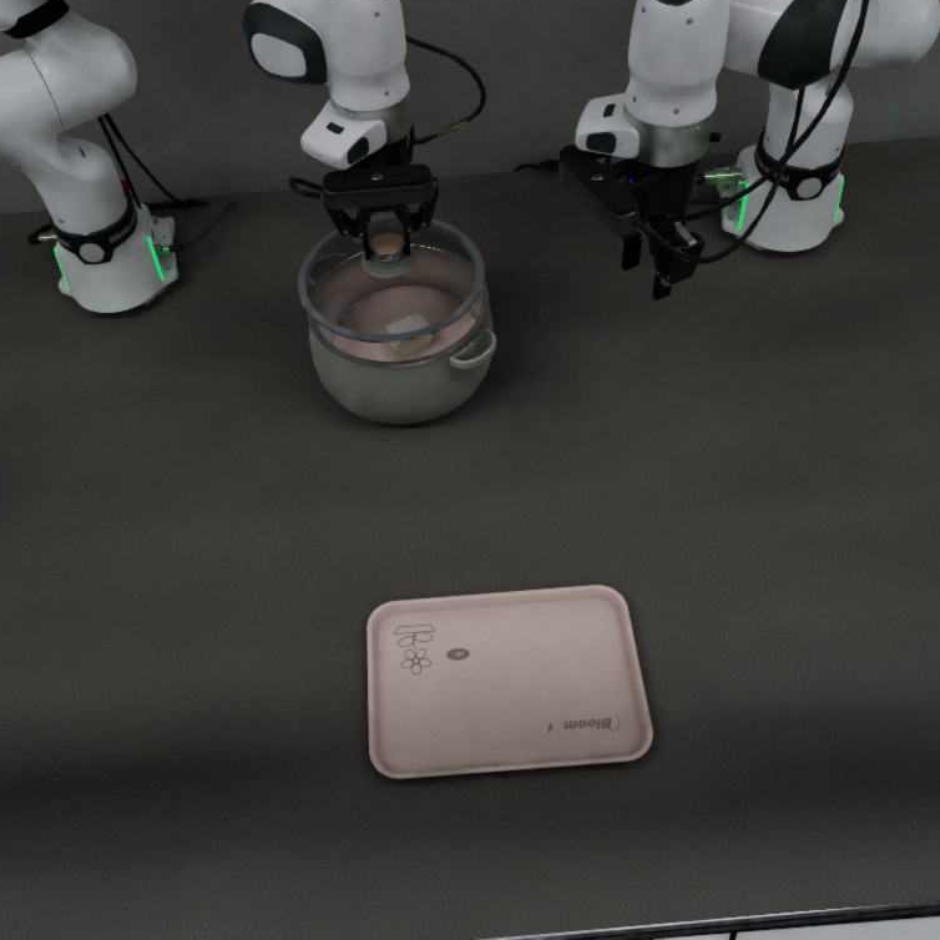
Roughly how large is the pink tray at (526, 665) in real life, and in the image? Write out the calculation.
Real span ≈ 30.8 cm
Opposite edges: (367, 691), (640, 670)
Apparent span = √((640 - 367)² + (691 - 670)²) = 274 px
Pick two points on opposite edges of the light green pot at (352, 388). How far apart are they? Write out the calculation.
Real span ≈ 24.4 cm
Opposite edges: (319, 375), (496, 343)
Apparent span = √((496 - 319)² + (375 - 343)²) = 180 px
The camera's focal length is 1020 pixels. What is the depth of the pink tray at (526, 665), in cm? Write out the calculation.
Distance = focal length · real span / apparent span = 1020 · 30.8 / 274 = 114.7 cm
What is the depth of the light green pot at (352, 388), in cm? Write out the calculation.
Distance = focal length · real span / apparent span = 1020 · 24.4 / 180 = 138.3 cm
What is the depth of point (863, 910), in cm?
99.5
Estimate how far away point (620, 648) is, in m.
1.173
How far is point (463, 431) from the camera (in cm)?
139.8
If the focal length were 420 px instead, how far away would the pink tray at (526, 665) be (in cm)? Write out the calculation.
Distance = focal length · real span / apparent span = 420 · 30.8 / 274 = 47.2 cm
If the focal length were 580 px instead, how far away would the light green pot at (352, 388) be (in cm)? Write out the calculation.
Distance = focal length · real span / apparent span = 580 · 24.4 / 180 = 78.6 cm
